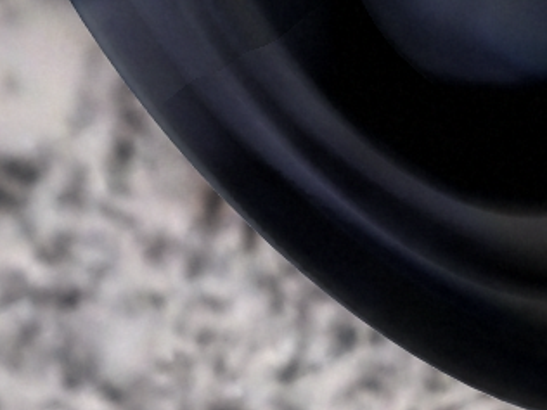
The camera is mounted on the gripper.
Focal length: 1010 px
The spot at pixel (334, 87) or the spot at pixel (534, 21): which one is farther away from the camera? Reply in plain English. From the camera's viewpoint, the farther of the spot at pixel (334, 87) and the spot at pixel (534, 21) is the spot at pixel (334, 87).
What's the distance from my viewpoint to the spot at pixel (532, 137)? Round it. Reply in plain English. The camera depth at the spot at pixel (532, 137) is 13 cm.
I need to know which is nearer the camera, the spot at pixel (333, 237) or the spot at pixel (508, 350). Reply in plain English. Between the spot at pixel (333, 237) and the spot at pixel (508, 350), the one that comes first in depth is the spot at pixel (508, 350).
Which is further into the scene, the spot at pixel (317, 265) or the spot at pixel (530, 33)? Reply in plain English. Out of the spot at pixel (317, 265) and the spot at pixel (530, 33), the one further from the camera is the spot at pixel (317, 265).
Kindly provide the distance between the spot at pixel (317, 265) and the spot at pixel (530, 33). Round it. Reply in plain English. The estimated distance from the spot at pixel (530, 33) to the spot at pixel (317, 265) is 5 cm.
